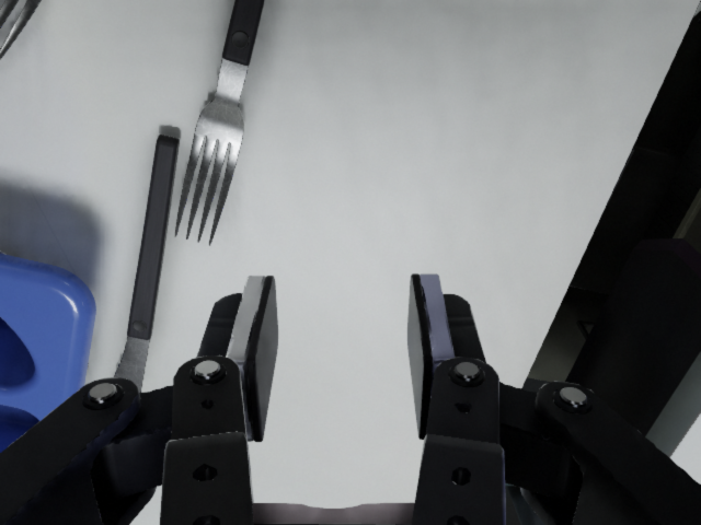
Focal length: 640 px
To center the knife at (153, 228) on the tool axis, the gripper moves 0.090 m left and 0.038 m down.
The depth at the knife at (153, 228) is 0.297 m.
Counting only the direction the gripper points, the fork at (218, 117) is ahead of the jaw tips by 0.135 m.
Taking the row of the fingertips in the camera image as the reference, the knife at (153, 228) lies above it.
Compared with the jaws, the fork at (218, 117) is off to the left.
